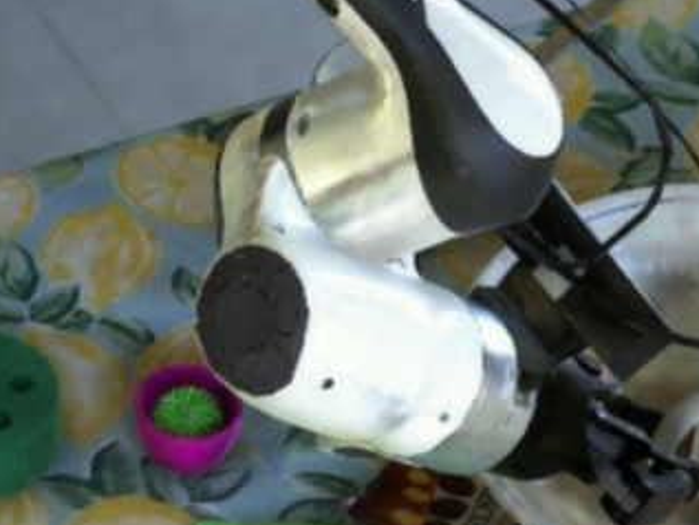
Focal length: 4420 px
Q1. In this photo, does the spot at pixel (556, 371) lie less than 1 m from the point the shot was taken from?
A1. no

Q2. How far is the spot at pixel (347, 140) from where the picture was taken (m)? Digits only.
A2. 2.14

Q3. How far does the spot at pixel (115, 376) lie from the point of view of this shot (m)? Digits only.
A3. 2.46

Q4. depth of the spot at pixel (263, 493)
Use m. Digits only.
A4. 2.41

